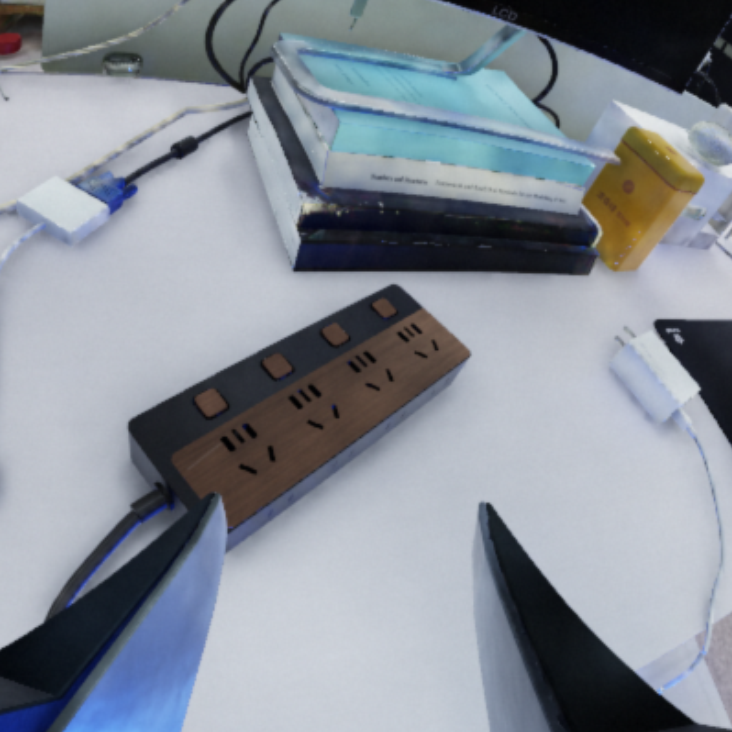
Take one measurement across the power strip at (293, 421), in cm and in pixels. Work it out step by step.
True size: about 7.3 cm
Edges: (247, 358), (333, 475)
Apparent size = sqrt((333 - 247)^2 + (475 - 358)^2) = 145 px
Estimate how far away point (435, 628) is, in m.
0.245
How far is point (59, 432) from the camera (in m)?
0.233
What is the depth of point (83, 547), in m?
0.205
